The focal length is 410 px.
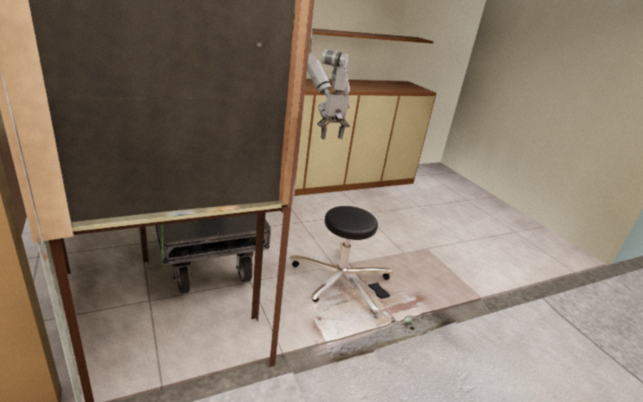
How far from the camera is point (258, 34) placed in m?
1.22

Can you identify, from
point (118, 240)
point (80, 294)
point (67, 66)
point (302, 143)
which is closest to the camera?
point (67, 66)

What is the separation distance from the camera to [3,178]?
1.23 meters

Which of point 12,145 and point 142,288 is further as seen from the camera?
point 142,288

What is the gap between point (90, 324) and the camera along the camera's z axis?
2.03 meters

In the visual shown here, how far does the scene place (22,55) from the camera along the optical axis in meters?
0.99

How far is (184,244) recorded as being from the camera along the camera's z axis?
2.05m

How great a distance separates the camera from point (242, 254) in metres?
2.34

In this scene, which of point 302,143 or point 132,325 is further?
point 302,143

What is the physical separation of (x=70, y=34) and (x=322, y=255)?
6.725ft

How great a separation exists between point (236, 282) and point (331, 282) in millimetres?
571

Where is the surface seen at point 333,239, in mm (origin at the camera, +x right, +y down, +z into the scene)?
(83, 282, 2990)

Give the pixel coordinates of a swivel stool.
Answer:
[364, 222]

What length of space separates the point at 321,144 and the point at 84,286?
195.8 centimetres

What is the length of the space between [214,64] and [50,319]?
1.65m

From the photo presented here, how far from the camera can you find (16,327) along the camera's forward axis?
4.563 feet

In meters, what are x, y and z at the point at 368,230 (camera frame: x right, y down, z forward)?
(0.258, 0.165, 2.256)

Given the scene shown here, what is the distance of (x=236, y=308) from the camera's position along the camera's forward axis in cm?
225.2
